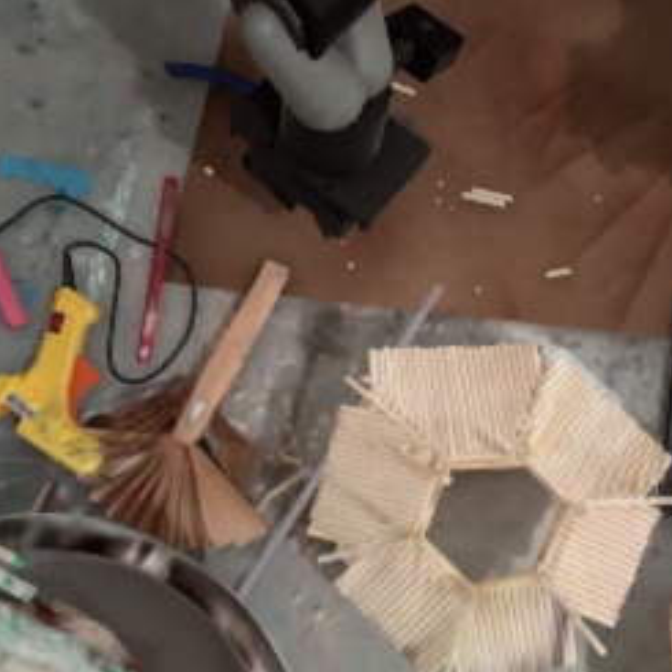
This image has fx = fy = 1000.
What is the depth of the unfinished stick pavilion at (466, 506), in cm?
62.2
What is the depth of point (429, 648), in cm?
60.9
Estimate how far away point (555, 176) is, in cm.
74.3
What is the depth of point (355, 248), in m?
0.745
